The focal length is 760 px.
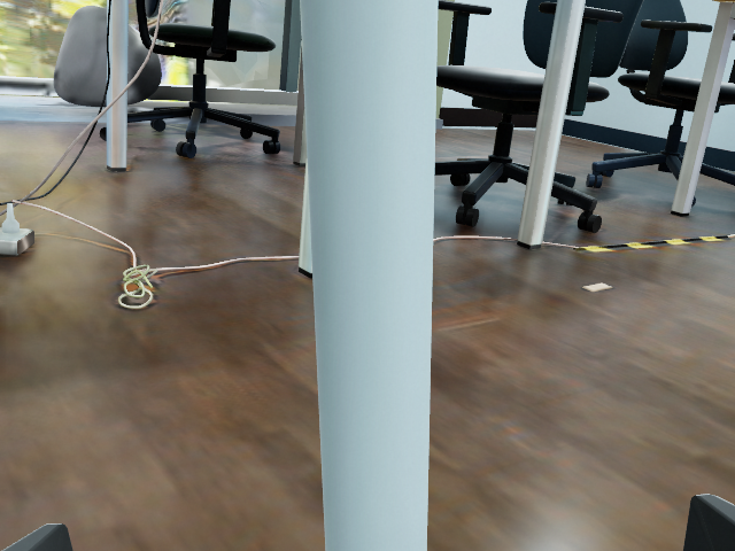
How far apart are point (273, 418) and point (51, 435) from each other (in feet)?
0.927

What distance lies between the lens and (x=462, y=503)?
35.29 inches

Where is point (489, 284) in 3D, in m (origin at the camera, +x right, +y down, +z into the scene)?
(0.279, 0.020, 1.730)

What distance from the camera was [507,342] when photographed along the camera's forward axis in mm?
1398

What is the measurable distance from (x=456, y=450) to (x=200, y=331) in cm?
51.7

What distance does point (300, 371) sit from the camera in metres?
1.191

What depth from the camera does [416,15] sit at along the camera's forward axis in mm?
88

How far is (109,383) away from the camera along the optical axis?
108.6cm

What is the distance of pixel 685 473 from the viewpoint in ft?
3.333

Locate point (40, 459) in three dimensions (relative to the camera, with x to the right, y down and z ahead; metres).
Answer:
(-0.384, 0.217, 0.891)

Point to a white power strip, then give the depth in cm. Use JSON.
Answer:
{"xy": [20, 238], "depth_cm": 157.9}

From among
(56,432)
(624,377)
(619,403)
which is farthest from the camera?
(624,377)

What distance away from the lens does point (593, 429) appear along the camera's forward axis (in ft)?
3.632

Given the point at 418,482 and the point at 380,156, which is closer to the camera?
the point at 380,156

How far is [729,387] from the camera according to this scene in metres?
1.308

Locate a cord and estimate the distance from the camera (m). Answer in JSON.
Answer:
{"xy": [131, 280], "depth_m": 1.423}

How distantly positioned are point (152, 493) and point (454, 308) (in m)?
0.831

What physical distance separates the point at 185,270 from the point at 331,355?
1540 millimetres

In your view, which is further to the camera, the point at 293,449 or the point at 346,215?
the point at 293,449
